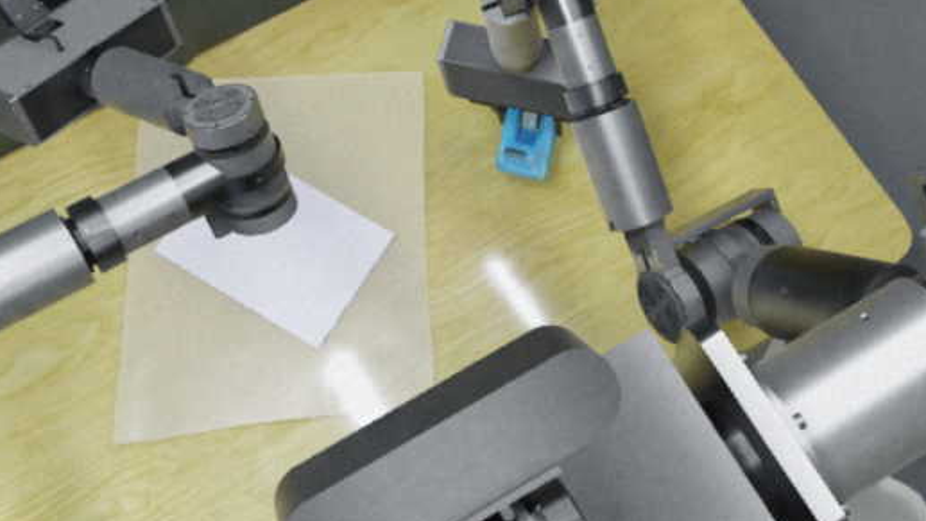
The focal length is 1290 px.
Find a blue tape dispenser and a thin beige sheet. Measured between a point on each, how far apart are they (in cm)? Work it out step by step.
Blue tape dispenser: at (516, 162), depth ≈ 134.1 cm
Thin beige sheet: at (391, 355), depth ≈ 133.6 cm
Difference across the image ≈ 23.9 cm
Depth difference = 134.1 - 133.6 = 0.5 cm
Total distance = sqrt(difference across the image^2 + depth difference^2) = sqrt(23.9^2 + 0.5^2) = 23.9 cm
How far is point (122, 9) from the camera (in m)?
1.02
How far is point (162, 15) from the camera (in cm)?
102.8
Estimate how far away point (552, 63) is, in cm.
121.2
